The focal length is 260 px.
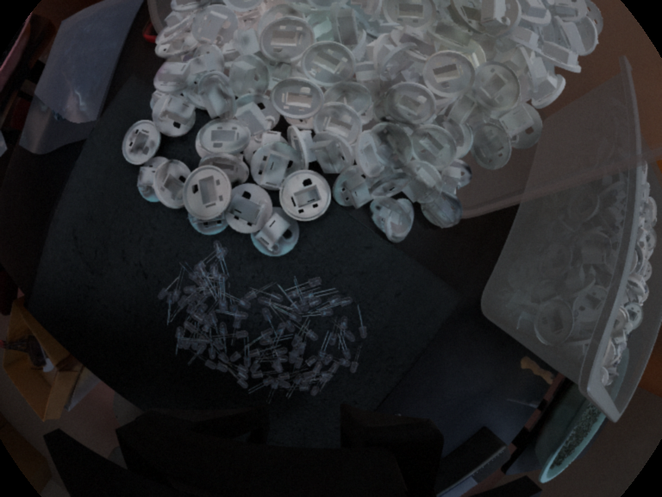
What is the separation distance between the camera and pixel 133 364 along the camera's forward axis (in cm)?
16.4

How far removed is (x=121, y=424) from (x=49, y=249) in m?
0.750

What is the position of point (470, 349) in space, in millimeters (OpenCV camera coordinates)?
(141, 102, 227)

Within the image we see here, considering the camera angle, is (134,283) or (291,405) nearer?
(134,283)

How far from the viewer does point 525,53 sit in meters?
0.092

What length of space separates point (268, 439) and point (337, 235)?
0.631 feet

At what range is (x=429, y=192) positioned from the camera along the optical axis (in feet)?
0.569

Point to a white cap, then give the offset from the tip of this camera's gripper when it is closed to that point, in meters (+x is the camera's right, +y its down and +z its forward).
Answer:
(208,183), offset (-0.065, -0.129, 0.035)

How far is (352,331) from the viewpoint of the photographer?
0.192m

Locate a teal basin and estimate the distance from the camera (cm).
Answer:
(571,417), 22.7 cm

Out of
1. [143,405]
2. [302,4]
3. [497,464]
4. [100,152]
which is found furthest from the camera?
[497,464]

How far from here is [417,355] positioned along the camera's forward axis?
0.199 metres

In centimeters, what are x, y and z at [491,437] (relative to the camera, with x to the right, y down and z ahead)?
(19.9, 23.4, 22.3)

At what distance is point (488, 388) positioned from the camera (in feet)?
0.791

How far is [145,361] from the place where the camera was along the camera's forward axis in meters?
0.167

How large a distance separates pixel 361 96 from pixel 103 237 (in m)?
0.218

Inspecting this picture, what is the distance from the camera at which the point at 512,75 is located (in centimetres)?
10.8

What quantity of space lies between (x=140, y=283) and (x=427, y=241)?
0.230 m

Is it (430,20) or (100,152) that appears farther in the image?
(100,152)
